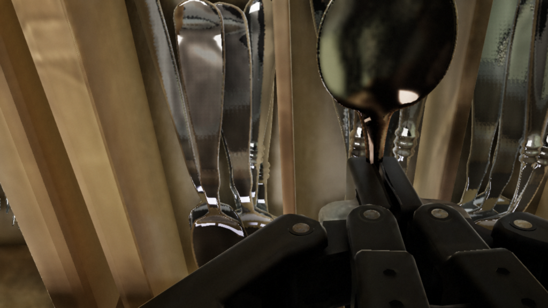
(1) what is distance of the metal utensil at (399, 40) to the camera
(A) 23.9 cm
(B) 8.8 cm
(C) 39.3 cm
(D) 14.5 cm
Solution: D
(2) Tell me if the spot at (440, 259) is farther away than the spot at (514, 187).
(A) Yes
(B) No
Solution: B
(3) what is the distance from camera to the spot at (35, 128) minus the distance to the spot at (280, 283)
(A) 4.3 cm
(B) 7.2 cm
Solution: B
